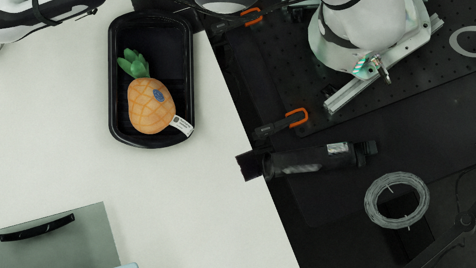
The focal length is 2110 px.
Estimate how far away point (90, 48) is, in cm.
382.2
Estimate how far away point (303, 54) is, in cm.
386.9
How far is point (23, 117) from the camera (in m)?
3.776
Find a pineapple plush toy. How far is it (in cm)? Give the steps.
Pixel: (143, 113)
Endpoints: (128, 111), (165, 87)
Size in pixels = sqrt((165 - 128)**2 + (111 - 87)**2) = 44 px
Physical size ~ 8.0 cm
Distance from the camera = focal length * physical size / size in pixels = 2110 * 8.0 / 44 = 383.6 cm
